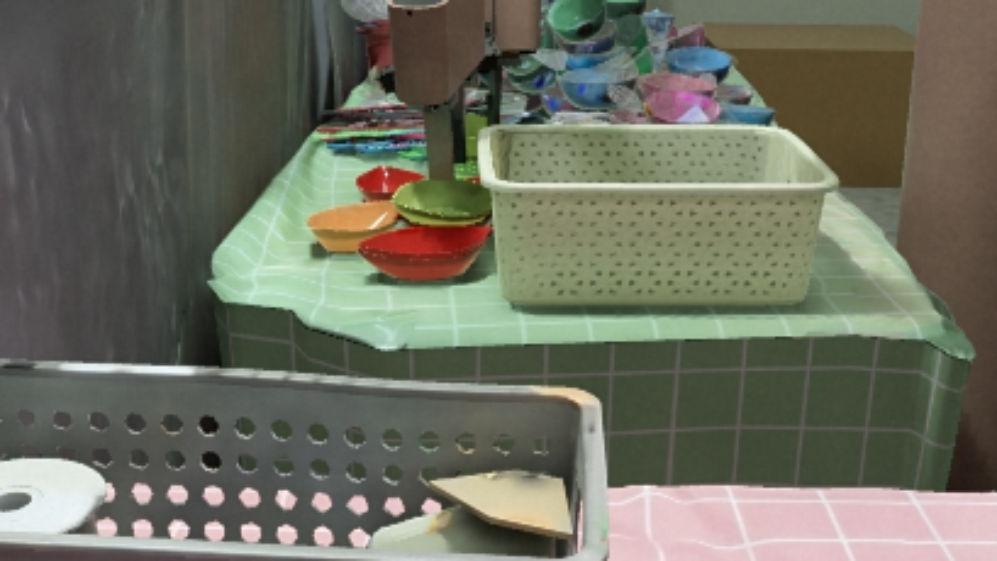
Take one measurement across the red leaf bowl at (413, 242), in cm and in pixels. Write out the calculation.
Real size ~ 9.7 cm
Edge pixels: (365, 241), (482, 241)
Apparent size = 482 - 365 = 117 px
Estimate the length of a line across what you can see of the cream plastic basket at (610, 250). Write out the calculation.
Real size ~ 25.1 cm
Edge pixels: (492, 214), (821, 214)
Apparent size = 821 - 492 = 329 px
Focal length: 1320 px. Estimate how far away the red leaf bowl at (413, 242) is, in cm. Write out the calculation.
Depth = focal length * real size / apparent size = 1320 * 9.7 / 117 = 109.4 cm
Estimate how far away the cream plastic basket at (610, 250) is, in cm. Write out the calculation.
Depth = focal length * real size / apparent size = 1320 * 25.1 / 329 = 100.7 cm
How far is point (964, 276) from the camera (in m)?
1.257
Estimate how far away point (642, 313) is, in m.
1.009
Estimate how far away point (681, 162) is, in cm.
117.3
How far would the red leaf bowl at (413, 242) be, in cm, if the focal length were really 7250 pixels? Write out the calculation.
Depth = focal length * real size / apparent size = 7250 * 9.7 / 117 = 601.1 cm
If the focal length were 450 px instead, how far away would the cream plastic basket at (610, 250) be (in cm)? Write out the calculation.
Depth = focal length * real size / apparent size = 450 * 25.1 / 329 = 34.3 cm
